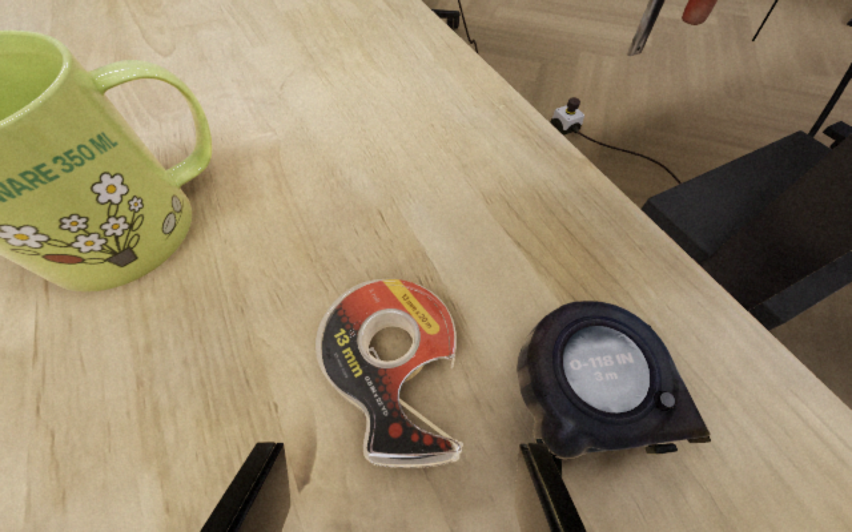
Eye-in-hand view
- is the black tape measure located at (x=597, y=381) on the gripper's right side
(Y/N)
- Y
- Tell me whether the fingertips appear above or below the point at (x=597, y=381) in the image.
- below
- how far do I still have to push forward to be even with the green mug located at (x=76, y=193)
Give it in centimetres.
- 7.5 cm
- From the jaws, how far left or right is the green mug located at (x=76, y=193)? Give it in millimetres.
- left by 146 mm
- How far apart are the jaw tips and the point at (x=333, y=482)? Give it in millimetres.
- 72 mm
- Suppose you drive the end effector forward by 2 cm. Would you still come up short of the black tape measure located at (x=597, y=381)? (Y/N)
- Y
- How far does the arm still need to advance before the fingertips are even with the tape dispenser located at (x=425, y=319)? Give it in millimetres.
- 78 mm
